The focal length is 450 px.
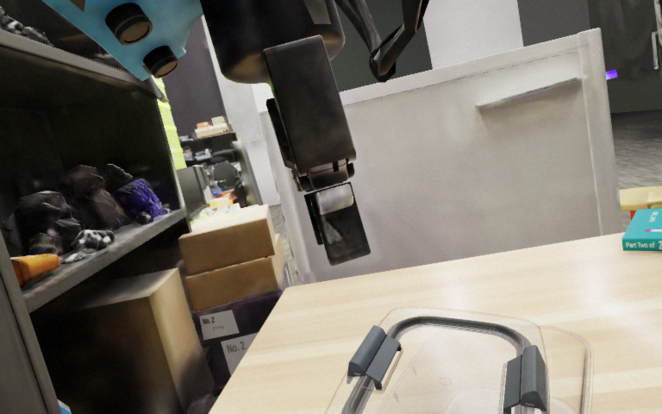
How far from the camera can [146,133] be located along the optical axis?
123.0 centimetres

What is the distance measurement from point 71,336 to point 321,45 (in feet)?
3.02

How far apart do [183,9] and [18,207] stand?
2.512ft

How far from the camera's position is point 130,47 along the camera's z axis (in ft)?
0.85

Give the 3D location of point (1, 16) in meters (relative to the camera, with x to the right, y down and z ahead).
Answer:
(-0.516, -0.297, 0.709)

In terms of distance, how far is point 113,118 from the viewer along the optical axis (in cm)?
122.3

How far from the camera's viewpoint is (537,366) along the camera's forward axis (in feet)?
1.02

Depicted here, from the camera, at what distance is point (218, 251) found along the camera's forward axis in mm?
1238

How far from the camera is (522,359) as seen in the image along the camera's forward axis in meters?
0.33

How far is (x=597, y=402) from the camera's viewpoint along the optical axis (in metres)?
0.37

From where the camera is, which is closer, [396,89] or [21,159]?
[21,159]

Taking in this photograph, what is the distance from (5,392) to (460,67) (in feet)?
4.53

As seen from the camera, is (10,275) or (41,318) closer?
(10,275)

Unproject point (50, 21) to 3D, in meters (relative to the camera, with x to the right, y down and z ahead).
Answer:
(-0.732, -0.482, 1.183)

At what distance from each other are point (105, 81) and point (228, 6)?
0.93m

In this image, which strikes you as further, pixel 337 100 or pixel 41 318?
pixel 41 318

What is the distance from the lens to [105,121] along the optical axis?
1.22 meters
